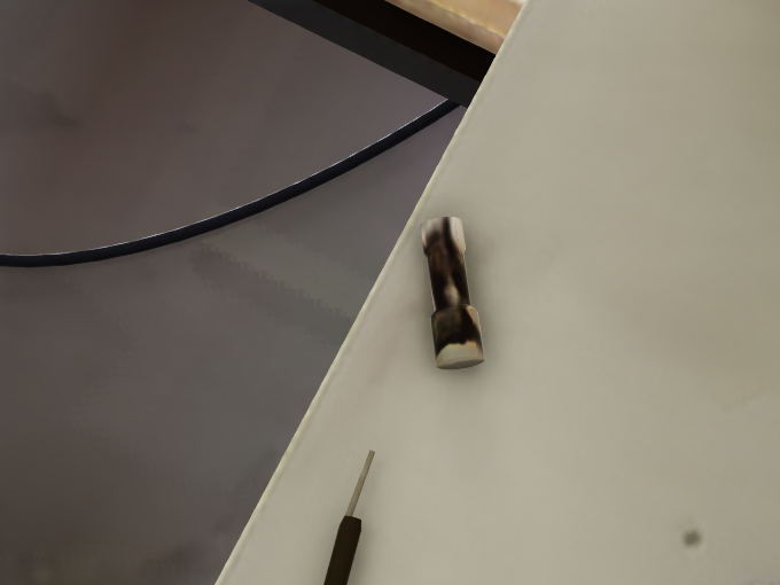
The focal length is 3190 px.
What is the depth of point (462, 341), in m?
0.772
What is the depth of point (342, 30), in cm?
98.8
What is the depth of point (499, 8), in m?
0.953
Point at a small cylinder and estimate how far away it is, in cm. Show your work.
Pixel: (450, 296)
Edges: (439, 218), (461, 368)
Apparent span = sqrt((461 - 439)^2 + (368 - 218)^2) = 152 px
Actual span: about 3.7 cm
Distance from the camera = focal length * actual span / apparent span = 3190 * 3.7 / 152 = 77.7 cm
